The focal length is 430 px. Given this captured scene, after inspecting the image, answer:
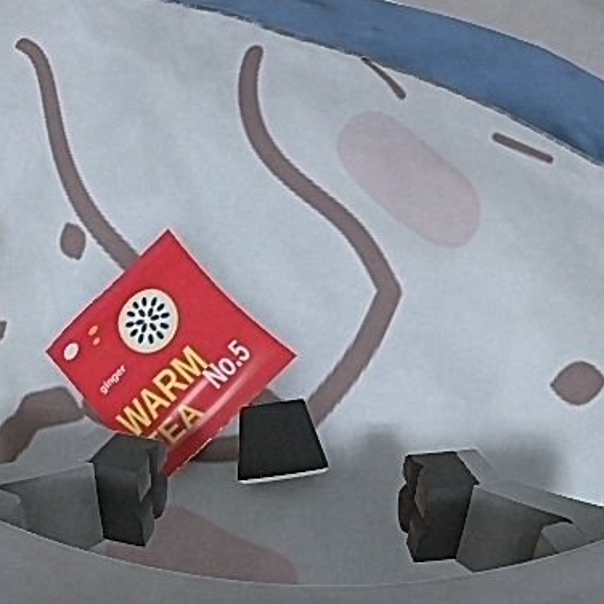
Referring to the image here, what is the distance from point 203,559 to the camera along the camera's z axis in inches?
5.05

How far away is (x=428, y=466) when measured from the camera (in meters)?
0.08

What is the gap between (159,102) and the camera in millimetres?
180

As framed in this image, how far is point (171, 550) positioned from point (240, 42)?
0.21 m

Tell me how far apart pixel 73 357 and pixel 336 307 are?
3.86 inches

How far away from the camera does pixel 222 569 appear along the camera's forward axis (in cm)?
12.8

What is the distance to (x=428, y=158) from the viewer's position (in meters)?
0.17

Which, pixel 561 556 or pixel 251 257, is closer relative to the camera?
pixel 561 556

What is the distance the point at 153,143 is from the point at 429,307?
0.14 metres

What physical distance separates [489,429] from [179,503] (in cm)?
11.0

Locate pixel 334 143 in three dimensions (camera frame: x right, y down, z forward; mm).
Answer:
(14, -66, 172)

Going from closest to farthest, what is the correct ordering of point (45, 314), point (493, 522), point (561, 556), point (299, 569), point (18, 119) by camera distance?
1. point (561, 556)
2. point (493, 522)
3. point (299, 569)
4. point (45, 314)
5. point (18, 119)

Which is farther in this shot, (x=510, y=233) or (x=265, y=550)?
(x=510, y=233)

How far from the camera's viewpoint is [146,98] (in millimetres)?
181

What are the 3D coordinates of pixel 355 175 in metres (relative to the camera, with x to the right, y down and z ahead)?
(0.022, -0.052, 0.172)

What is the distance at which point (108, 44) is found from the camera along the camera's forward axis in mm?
184

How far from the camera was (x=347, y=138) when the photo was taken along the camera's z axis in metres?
0.17
